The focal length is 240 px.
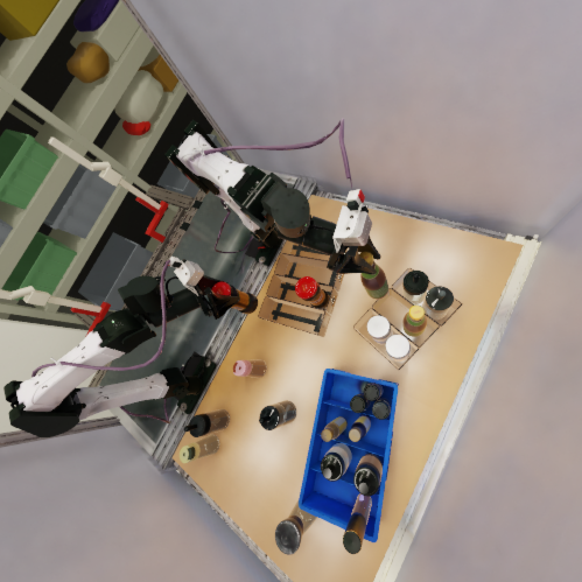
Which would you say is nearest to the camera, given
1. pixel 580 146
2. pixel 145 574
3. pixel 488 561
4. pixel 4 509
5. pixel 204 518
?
pixel 488 561

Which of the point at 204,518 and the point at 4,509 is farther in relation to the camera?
the point at 204,518

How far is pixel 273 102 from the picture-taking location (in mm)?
754

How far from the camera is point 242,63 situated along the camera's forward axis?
0.707 metres

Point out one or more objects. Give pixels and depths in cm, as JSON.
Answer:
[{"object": "black lid clear jar", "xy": [294, 526], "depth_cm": 49.6}, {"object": "black lid bottle", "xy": [332, 461], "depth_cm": 52.2}, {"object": "yellow cap sauce bottle", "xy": [379, 281], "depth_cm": 52.0}]

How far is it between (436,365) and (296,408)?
17.01 inches

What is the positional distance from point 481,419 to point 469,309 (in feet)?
0.928

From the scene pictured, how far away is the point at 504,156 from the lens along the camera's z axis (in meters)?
0.480

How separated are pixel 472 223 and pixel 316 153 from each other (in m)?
0.552

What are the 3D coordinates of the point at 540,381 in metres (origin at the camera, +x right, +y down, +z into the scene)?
(0.388, 0.141, 0.296)

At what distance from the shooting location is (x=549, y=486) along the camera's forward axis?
198mm

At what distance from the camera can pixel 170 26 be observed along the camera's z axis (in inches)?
29.48

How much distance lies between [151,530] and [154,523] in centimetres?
2.1

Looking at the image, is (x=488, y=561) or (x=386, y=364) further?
(x=386, y=364)

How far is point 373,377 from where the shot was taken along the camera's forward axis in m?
0.637

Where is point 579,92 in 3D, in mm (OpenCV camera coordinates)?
(468, -316, 341)

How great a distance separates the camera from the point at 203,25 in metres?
0.681

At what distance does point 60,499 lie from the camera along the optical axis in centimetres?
66.7
